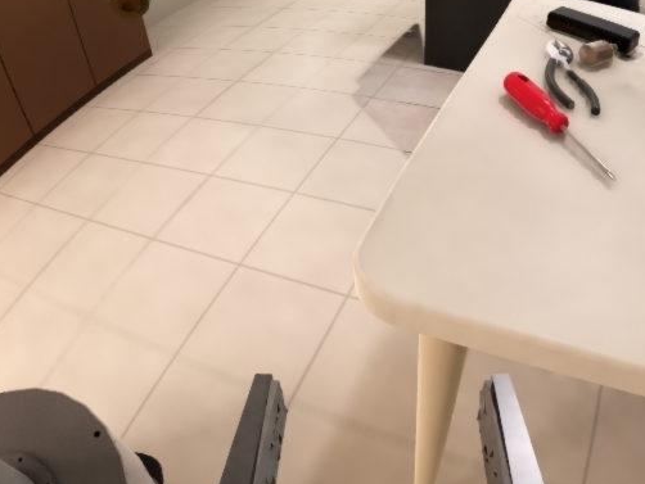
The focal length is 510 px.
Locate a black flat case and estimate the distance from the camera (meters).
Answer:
(621, 36), 0.644 meters

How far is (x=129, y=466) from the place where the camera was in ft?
2.477

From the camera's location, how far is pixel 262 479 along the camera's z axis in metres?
0.104

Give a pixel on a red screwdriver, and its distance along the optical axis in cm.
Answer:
(533, 107), 51.6 cm

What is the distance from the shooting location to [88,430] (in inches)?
30.93

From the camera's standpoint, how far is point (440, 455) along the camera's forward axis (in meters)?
0.676

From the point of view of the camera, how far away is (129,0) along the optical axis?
2.083 ft

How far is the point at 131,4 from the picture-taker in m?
0.646

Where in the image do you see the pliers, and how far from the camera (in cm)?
(556,54), 63.1 cm

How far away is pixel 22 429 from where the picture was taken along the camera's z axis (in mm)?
796
